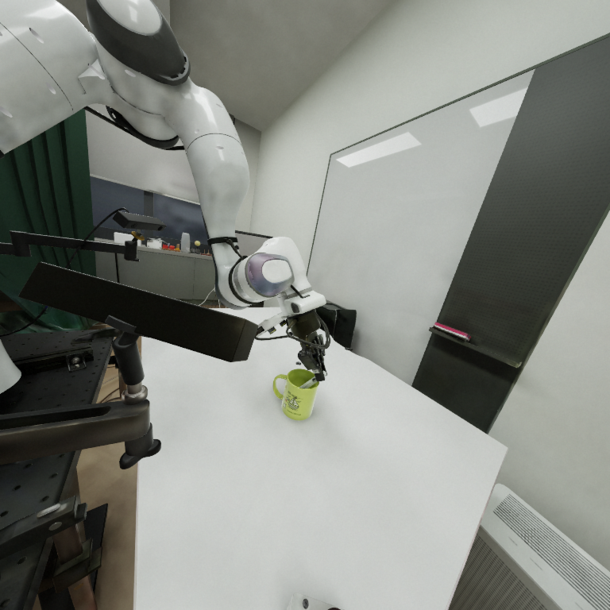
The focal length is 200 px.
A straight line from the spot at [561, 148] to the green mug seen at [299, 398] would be 1137 mm long.
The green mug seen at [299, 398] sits 493 mm from the camera.
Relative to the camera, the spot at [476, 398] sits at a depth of 832 mm.
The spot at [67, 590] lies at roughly 459 mm from the camera.
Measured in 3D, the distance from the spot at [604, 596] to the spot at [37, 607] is 1501 mm.
